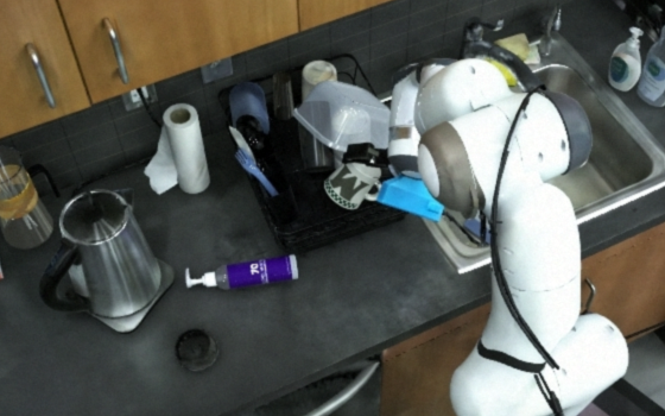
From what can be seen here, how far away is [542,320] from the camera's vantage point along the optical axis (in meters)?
1.123

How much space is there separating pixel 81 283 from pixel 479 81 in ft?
2.826

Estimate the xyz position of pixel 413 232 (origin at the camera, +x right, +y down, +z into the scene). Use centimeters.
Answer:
(16.3, 4.9, 185.3)

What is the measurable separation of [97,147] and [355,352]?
0.676 meters

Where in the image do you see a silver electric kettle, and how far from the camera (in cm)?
(96, 238), 156.8 cm

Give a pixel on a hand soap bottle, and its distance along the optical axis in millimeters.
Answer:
(621, 67), 2017 millimeters

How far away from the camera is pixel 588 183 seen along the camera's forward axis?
6.821 ft

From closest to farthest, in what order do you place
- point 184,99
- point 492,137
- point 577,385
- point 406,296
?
1. point 492,137
2. point 577,385
3. point 406,296
4. point 184,99

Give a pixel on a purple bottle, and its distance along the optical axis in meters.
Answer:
(264, 271), 1.753 meters

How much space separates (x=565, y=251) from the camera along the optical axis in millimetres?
1077

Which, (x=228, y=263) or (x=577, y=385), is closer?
(x=577, y=385)

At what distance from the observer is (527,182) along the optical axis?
3.575 feet

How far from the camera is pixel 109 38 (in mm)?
1307

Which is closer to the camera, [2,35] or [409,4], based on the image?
[2,35]

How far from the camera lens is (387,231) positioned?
1.856 m

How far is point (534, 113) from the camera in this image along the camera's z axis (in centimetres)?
109.9

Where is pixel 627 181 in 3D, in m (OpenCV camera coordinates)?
(0.661, -0.060, 2.061)

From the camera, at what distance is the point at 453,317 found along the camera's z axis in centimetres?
177.8

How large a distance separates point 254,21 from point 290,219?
1.640 feet

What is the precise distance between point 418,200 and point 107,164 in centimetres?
69.4

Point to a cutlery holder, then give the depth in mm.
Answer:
(282, 209), 1765 mm
